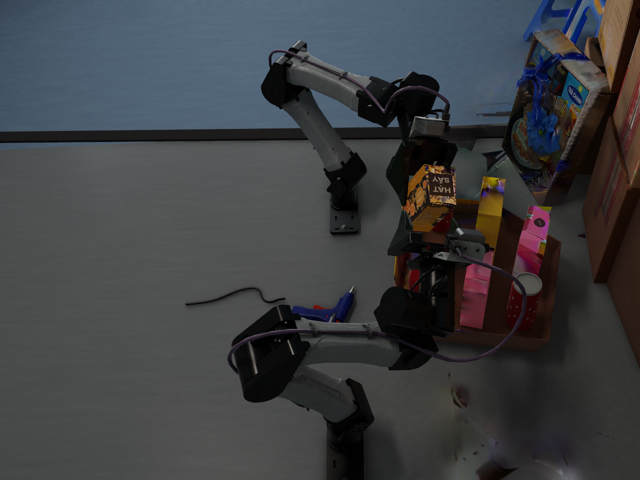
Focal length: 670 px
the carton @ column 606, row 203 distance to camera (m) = 1.4
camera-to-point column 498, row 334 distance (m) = 1.3
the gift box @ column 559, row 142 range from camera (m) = 1.6
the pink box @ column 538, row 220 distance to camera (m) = 1.3
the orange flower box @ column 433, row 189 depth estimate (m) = 1.2
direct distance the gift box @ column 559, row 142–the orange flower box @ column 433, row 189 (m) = 0.5
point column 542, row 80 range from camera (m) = 1.6
